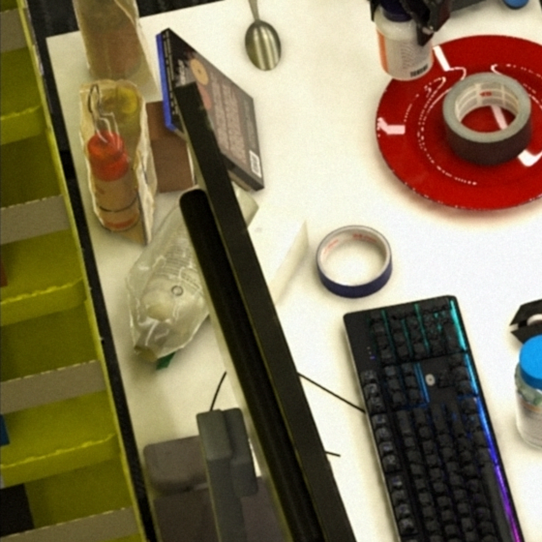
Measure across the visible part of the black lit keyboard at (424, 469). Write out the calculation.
Physical size ≈ 13.5 cm
Edges: (384, 480), (500, 451)
Size in pixels = √((500 - 384)² + (480 - 451)²) = 120 px
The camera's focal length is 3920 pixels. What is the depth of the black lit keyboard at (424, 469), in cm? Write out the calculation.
Depth = focal length · physical size / size in pixels = 3920 · 13.5 / 120 = 441.0 cm
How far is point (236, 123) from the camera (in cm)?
459.5
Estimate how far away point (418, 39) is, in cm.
452.4
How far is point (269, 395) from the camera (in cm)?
387.7
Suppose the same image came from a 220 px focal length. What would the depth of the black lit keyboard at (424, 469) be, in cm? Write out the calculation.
Depth = focal length · physical size / size in pixels = 220 · 13.5 / 120 = 24.8 cm
